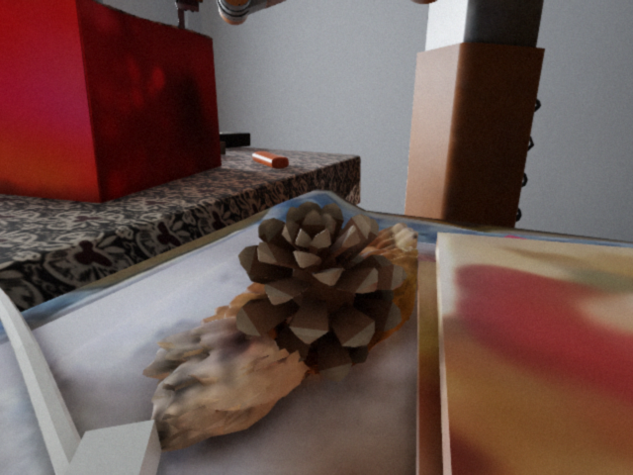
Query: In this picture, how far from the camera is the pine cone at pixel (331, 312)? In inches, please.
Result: 3.8
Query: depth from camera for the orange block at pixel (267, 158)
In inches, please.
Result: 17.7
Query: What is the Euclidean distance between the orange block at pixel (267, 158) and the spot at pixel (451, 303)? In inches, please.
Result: 14.7
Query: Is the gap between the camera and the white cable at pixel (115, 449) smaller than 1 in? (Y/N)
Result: N
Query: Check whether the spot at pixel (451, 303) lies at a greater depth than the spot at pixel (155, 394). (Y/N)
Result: Y
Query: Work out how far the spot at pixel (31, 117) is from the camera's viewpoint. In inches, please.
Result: 10.7
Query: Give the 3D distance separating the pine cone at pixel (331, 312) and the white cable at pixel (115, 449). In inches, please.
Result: 1.9
